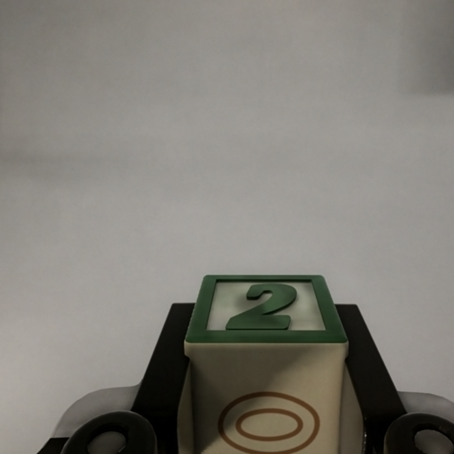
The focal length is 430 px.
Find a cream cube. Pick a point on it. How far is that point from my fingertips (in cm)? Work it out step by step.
Where the fingertips would meet: at (264, 342), depth ≈ 10.2 cm
Cream cube: at (297, 346), depth ≈ 7.7 cm
Ahead = object depth − fingertip depth = 7.7 − 10.2 = -2.5 cm
Right of the fingertips ≈ 0.5 cm
Down from the fingertips ≈ -0.8 cm
Distance = √(ahead² + right² + down²) = √((-2.5)² + 0.5² + (-0.8)²) = 2.7 cm
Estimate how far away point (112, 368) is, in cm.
19.0
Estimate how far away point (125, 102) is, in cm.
16.0
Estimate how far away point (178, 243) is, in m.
0.174
